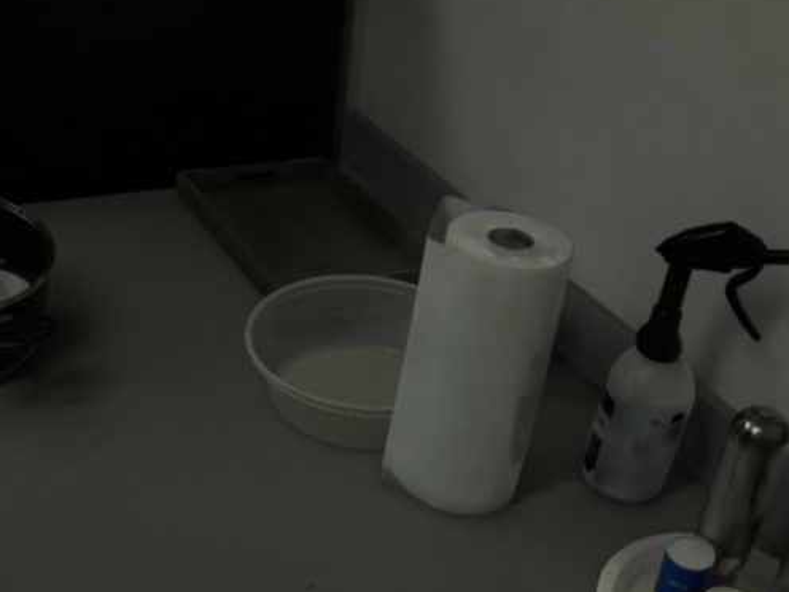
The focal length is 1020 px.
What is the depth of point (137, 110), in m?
1.541
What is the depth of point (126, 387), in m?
1.109
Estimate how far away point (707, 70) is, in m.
1.026
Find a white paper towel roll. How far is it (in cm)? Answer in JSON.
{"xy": [506, 266], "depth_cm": 86.4}
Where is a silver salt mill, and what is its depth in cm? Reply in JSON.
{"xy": [746, 454], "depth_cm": 82.4}
